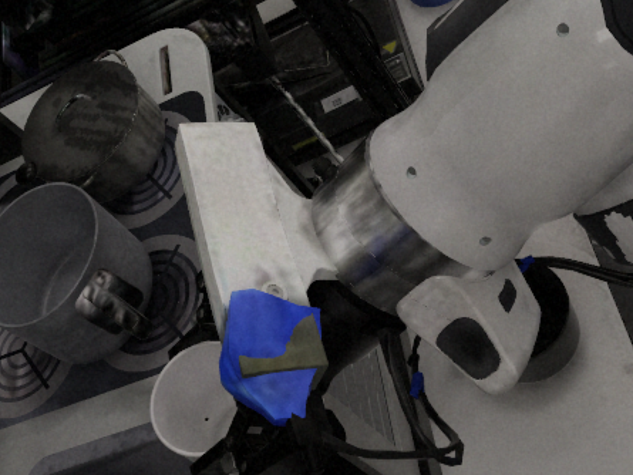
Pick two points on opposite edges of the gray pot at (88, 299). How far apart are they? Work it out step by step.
Physical size ≈ 11.5 cm
Edge pixels: (19, 337), (120, 223)
Apparent size = √((120 - 19)² + (337 - 223)²) = 152 px
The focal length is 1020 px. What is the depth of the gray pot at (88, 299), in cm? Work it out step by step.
Distance from the camera = focal length × physical size / apparent size = 1020 × 11.5 / 152 = 77.2 cm
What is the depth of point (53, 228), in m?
0.841
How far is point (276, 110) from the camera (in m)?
1.450
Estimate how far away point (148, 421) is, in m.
0.754
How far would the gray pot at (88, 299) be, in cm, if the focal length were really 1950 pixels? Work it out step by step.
Distance from the camera = focal length × physical size / apparent size = 1950 × 11.5 / 152 = 147.5 cm
